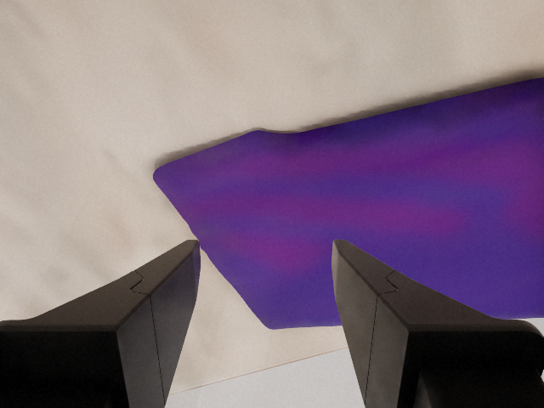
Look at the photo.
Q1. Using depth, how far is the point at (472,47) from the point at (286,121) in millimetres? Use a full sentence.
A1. Between the point at (472,47) and the point at (286,121), the distance is 106 mm.

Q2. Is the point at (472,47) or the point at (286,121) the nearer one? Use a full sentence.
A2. Comparing the point at (472,47) with the point at (286,121), the nearer to the camera is the point at (472,47).

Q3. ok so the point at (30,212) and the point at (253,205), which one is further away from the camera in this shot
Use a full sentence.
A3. Checking the point at (30,212) against the point at (253,205), the farther from the camera turns out to be the point at (30,212).

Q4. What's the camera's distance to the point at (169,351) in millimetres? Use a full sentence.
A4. The point at (169,351) sits 154 mm from the camera.

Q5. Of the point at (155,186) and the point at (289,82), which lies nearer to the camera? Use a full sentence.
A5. Depth-wise, of the point at (155,186) and the point at (289,82), the nearer is the point at (289,82).

